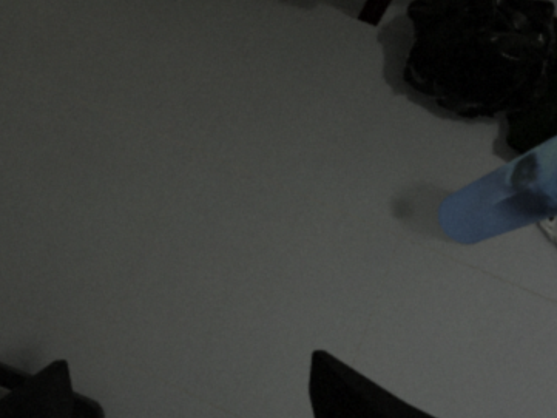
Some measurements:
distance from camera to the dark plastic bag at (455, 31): 672 mm
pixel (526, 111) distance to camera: 746 mm
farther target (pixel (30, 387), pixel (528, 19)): pixel (528, 19)
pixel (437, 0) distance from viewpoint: 726 mm
